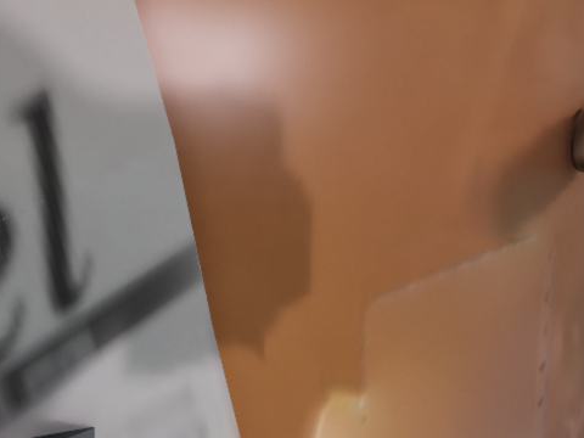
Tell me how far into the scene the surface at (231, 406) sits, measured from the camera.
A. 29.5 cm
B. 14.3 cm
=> B.
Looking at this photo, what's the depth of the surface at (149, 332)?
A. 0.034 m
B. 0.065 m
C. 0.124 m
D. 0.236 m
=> C.
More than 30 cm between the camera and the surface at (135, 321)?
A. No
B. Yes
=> A.
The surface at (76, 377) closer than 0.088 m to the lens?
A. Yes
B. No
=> B.
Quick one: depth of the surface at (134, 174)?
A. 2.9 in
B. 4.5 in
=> B.
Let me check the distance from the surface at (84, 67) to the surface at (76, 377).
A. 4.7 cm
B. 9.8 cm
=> A.
